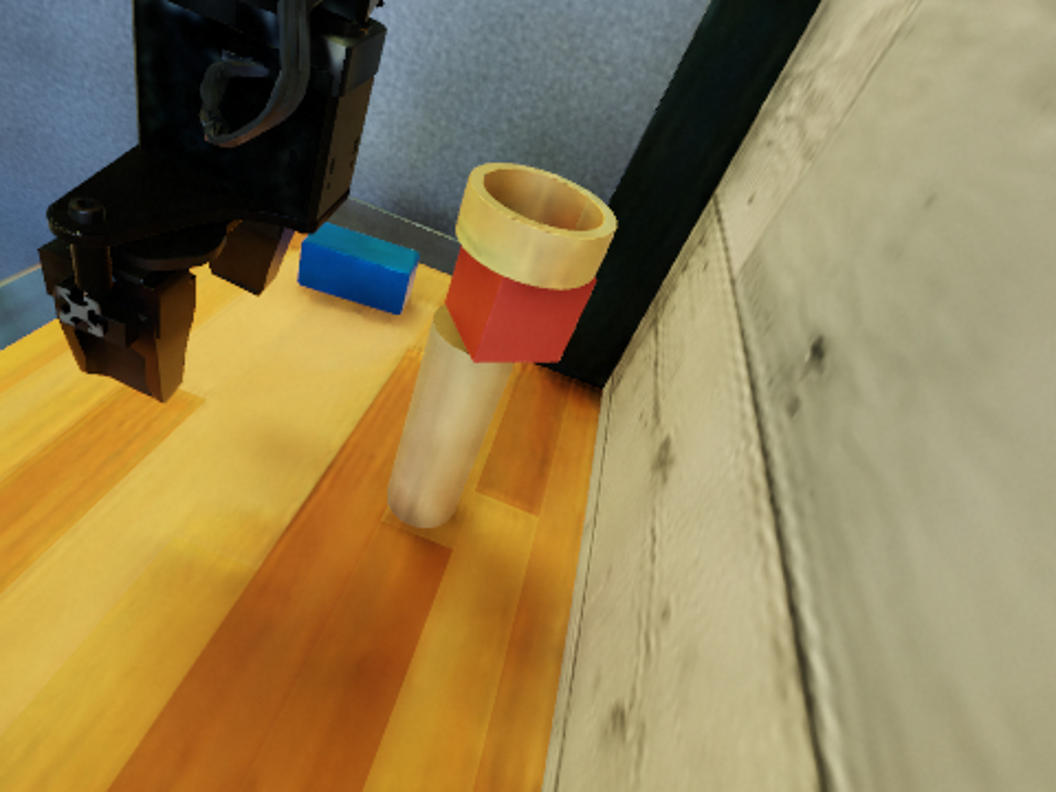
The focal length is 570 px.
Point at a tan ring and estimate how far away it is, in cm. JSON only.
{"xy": [500, 216], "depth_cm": 13.6}
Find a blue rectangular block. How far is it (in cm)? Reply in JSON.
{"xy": [377, 280], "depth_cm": 30.8}
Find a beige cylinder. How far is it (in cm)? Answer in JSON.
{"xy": [423, 456], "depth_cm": 19.9}
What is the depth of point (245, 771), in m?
0.154
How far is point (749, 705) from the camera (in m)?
0.091
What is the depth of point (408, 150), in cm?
40.2
